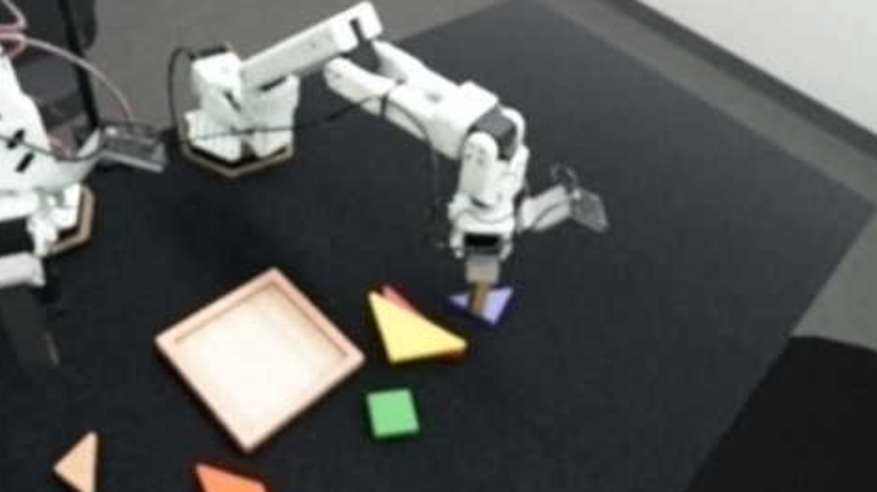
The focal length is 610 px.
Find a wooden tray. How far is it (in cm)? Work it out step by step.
Pixel: (271, 355)
Endpoints: (200, 396), (315, 308)
Span in pixels = √((315 - 200)² + (396 - 308)²) = 145 px
Actual span ≈ 12.4 cm
Distance = focal length · actual span / span in pixels = 610 · 12.4 / 145 = 52.2 cm
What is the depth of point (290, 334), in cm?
53.6
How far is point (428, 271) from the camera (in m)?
0.61
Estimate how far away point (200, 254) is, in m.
0.58
